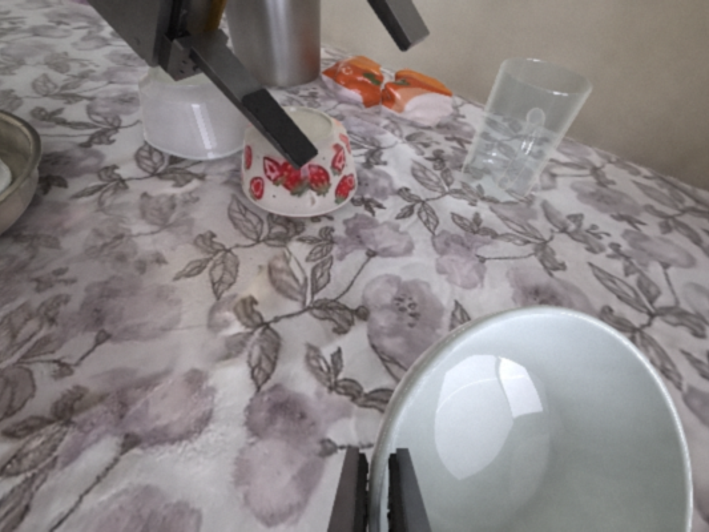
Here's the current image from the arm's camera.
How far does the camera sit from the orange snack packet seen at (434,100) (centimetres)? 43.2 cm.
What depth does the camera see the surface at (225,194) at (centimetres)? 30.4 cm.
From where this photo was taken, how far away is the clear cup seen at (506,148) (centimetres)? 28.5 cm.
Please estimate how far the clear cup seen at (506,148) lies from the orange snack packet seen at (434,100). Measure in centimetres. 19.4 cm.
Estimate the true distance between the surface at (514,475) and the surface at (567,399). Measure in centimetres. 4.2 cm.
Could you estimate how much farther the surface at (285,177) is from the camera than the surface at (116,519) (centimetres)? 11.2 cm.
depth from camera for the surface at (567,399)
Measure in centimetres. 13.2 cm.
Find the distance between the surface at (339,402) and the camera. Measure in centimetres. 19.1 cm.
